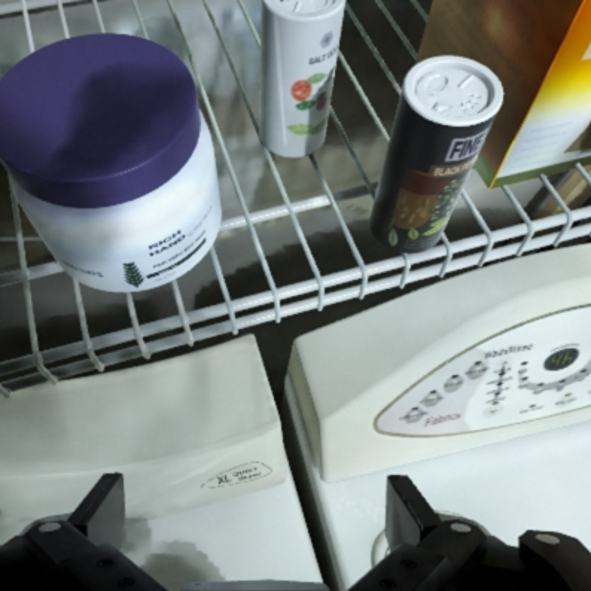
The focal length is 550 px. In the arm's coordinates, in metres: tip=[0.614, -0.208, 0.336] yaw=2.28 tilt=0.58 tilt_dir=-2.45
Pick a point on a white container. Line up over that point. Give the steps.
White container: at (285, 112)
Going straight down, the gripper lands at: (251, 564)
Offset right in the picture ≈ 0.018 m
Offset up in the picture ≈ 0.207 m
Picture right, in the arm's axes = (cos(yaw), sin(yaw)) = (cos(2.28), sin(2.28)) = (-0.651, 0.759)
Picture up, in the arm's axes = (-sin(yaw), cos(yaw)) = (-0.759, -0.651)
Move = offset right × picture right + offset up × picture up = 0.018 × (-0.651, 0.759) + 0.207 × (-0.759, -0.651) = (-0.169, -0.121) m
New position = tip + move = (0.614, -0.208) + (-0.169, -0.121) = (0.445, -0.329) m
Distance to move = √((-0.169)² + (-0.121)²) = 0.208 m
Lined up to begin with (within 0.02 m)? 0.208 ≥ 0.02, so no
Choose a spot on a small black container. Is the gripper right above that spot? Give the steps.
Small black container: at (429, 165)
Going straight down, the gripper lands at: (251, 564)
Offset right in the picture ≈ 0.078 m
Offset up in the picture ≈ 0.136 m
Picture right, in the arm's axes = (cos(yaw), sin(yaw)) = (cos(2.28), sin(2.28)) = (-0.651, 0.759)
Picture up, in the arm's axes = (-sin(yaw), cos(yaw)) = (-0.759, -0.651)
Move = offset right × picture right + offset up × picture up = 0.078 × (-0.651, 0.759) + 0.136 × (-0.759, -0.651) = (-0.154, -0.029) m
New position = tip + move = (0.614, -0.208) + (-0.154, -0.029) = (0.460, -0.237) m
Distance to move = √((-0.154)² + (-0.029)²) = 0.157 m
Lined up (within 0.02 m)? 0.157 ≥ 0.02, so no
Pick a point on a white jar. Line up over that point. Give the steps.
White jar: at (100, 240)
Going straight down, the gripper lands at: (251, 564)
Offset right in the picture ≈ -0.069 m
Offset up in the picture ≈ 0.110 m
Picture right, in the arm's axes = (cos(yaw), sin(yaw)) = (cos(2.28), sin(2.28)) = (-0.651, 0.759)
Picture up, in the arm's axes = (-sin(yaw), cos(yaw)) = (-0.759, -0.651)
Move = offset right × picture right + offset up × picture up = -0.069 × (-0.651, 0.759) + 0.110 × (-0.759, -0.651) = (-0.039, -0.124) m
New position = tip + move = (0.614, -0.208) + (-0.039, -0.124) = (0.575, -0.332) m
Distance to move = √((-0.039)² + (-0.124)²) = 0.130 m
Lined up to begin with (within 0.02 m)? 0.130 ≥ 0.02, so no
